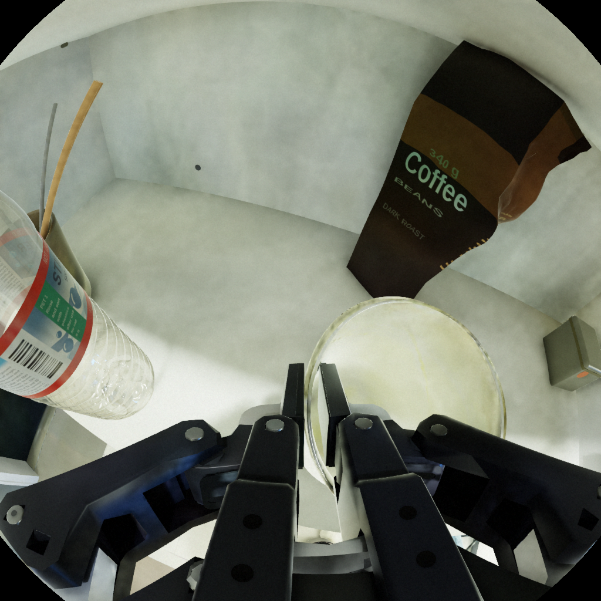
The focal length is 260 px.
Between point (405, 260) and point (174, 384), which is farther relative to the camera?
point (405, 260)

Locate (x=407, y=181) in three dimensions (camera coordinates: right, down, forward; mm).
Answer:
(74, -83, 159)

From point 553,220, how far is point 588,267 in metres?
0.107

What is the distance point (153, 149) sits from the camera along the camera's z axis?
0.247 m

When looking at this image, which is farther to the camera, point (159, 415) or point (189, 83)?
point (189, 83)

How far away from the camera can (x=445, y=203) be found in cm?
14.5

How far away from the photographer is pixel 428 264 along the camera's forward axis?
170 millimetres

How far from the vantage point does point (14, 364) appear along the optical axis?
0.144 ft

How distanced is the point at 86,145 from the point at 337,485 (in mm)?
407

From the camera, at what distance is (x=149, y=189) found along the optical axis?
0.281 m

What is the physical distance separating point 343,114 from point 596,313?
16.38 inches

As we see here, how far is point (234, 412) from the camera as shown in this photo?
0.163m

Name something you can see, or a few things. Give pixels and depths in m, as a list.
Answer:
- dark packet (449,192): 0.139 m
- small grey container (563,356): 0.196 m
- stirrer (57,178): 0.103 m

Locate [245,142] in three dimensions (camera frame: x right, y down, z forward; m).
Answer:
(-0.055, -0.156, 0.224)

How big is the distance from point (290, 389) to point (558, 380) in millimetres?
334

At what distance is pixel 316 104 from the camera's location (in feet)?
0.585

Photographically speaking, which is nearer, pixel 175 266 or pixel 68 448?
pixel 175 266

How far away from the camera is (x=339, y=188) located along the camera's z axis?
24.1cm
